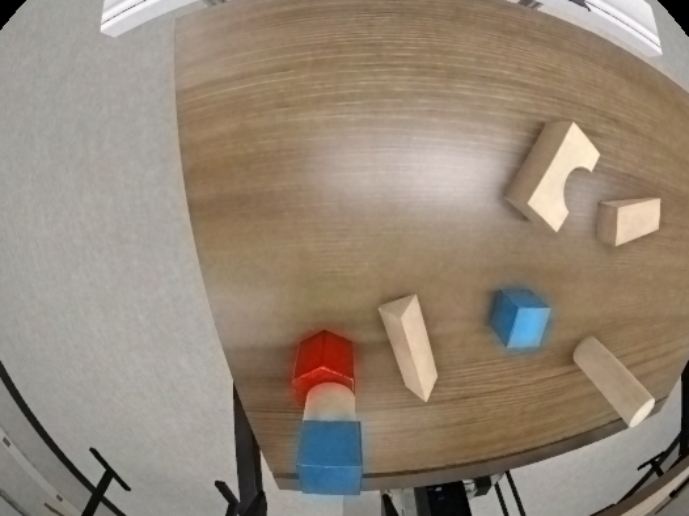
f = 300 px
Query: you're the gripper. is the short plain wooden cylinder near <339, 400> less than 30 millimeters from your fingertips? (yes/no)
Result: No.
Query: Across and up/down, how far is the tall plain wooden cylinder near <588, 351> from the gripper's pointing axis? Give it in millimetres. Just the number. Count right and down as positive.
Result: 222, -49
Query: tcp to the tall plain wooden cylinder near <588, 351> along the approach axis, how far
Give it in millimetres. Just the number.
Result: 73
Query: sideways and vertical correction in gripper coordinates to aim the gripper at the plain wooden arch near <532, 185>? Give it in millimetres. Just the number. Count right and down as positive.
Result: 114, -162
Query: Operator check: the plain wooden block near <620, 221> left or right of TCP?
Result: right
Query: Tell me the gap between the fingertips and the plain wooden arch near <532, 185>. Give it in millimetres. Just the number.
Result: 199
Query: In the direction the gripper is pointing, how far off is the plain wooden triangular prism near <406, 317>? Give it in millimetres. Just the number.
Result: 60
